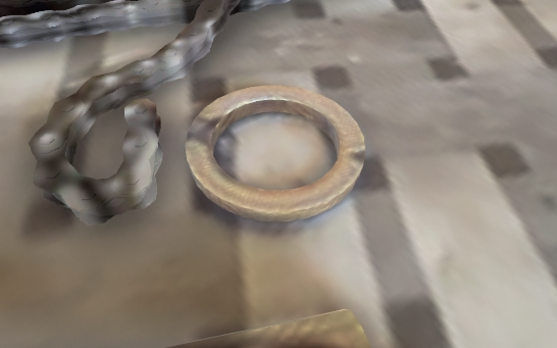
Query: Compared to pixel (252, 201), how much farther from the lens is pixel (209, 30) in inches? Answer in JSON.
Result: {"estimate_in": 1.8}
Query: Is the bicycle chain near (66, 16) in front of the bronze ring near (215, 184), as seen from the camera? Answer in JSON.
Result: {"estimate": false}
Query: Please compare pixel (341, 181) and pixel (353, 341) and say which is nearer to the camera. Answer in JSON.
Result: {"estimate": "pixel (353, 341)"}
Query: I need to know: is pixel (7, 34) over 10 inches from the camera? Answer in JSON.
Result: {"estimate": false}
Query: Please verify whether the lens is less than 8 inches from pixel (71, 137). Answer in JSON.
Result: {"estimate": true}
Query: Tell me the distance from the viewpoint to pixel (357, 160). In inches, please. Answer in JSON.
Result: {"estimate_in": 4.6}
